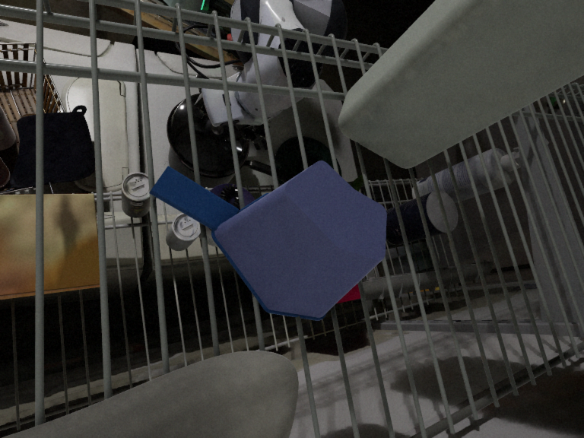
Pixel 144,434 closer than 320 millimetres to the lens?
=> Yes
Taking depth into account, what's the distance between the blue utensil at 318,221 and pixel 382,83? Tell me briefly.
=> roughly 108 millimetres
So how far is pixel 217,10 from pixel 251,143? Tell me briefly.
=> About 602 millimetres apart.
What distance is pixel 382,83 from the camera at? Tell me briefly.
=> 212 millimetres from the camera.
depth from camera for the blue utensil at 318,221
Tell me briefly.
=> 166 millimetres, roughly.
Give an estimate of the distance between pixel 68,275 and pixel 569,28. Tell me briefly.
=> It comes to 452 millimetres.
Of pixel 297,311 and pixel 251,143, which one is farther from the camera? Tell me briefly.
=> My answer is pixel 251,143.
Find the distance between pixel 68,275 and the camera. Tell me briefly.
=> Somewhere near 366 millimetres.
